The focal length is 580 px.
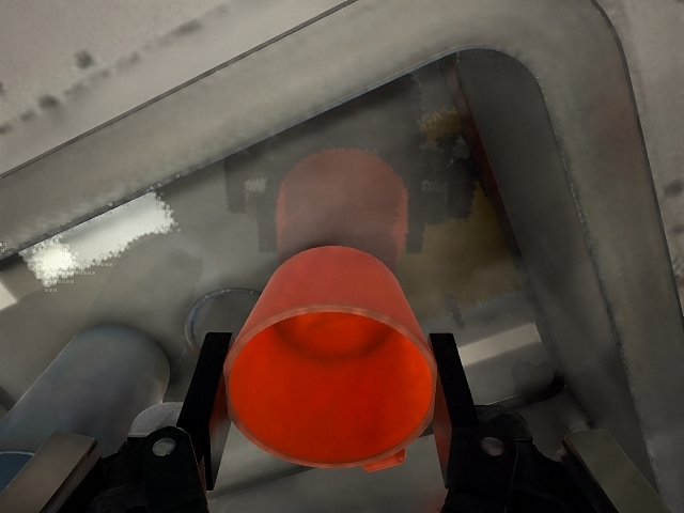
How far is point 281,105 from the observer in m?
0.10

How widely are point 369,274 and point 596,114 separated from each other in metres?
0.07

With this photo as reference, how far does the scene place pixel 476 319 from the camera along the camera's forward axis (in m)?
0.21

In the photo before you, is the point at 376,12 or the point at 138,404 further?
the point at 138,404

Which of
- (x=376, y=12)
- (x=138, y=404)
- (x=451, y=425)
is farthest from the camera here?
(x=138, y=404)

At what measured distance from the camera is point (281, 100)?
10.3 centimetres

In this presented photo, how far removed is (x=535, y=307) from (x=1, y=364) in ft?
0.67

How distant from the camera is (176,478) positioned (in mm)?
114

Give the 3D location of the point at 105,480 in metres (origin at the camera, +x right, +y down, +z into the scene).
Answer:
(-0.049, 0.047, 0.121)

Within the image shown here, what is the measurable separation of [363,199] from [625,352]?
0.09m

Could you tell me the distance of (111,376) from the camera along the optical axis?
189mm

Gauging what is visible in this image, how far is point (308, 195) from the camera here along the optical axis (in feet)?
0.61

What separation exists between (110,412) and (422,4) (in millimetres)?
148

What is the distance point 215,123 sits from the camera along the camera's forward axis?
106mm

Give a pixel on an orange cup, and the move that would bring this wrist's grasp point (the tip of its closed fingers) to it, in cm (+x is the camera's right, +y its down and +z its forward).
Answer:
(337, 326), offset (0.1, -0.3, 1.9)

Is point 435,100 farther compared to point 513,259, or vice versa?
point 513,259

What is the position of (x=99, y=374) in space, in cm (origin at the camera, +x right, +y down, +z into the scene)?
(-7.8, 3.8, 18.7)

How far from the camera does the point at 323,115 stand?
0.566 ft
